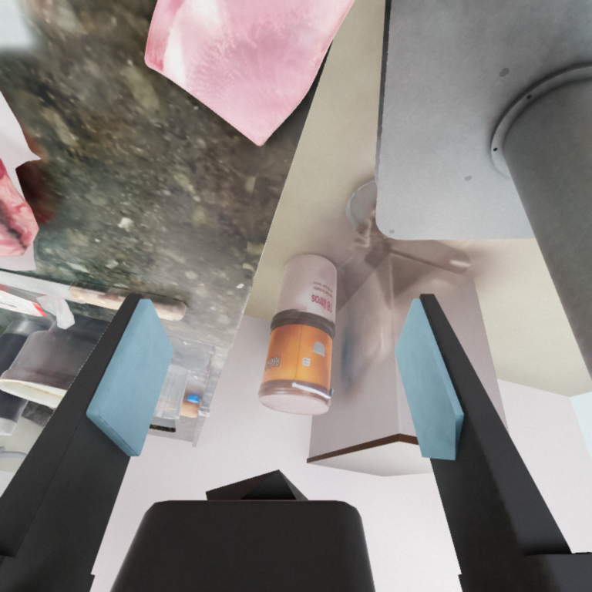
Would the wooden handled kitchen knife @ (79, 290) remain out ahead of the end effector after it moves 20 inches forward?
No
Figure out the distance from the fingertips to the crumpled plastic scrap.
17.3 inches
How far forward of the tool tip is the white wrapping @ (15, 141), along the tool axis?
6.4 inches
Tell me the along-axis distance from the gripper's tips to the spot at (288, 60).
5.2 inches
